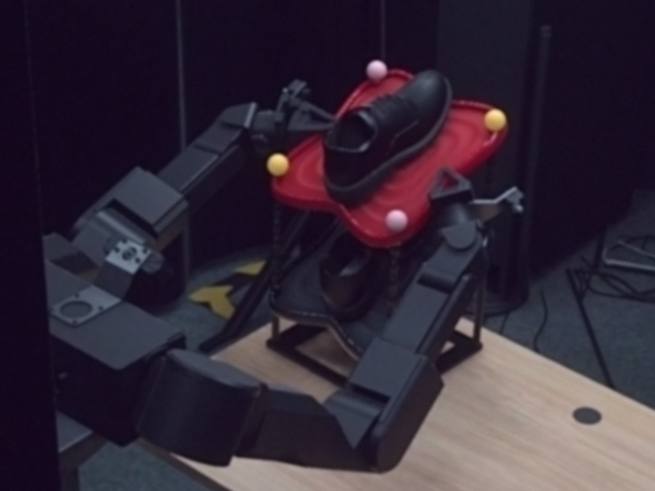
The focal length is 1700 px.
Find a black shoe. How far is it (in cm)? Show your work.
Position in the image: (376, 136)
Edges: (359, 105), (405, 160)
Span in the image = sqrt((405 - 359)^2 + (160 - 105)^2) = 72 px
True span: about 11.3 cm
Distance from the camera = focal length * true span / span in the image = 1700 * 11.3 / 72 = 266.8 cm
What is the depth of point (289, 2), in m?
4.04
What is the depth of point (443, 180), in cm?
258.3
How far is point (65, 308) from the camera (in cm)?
210.7
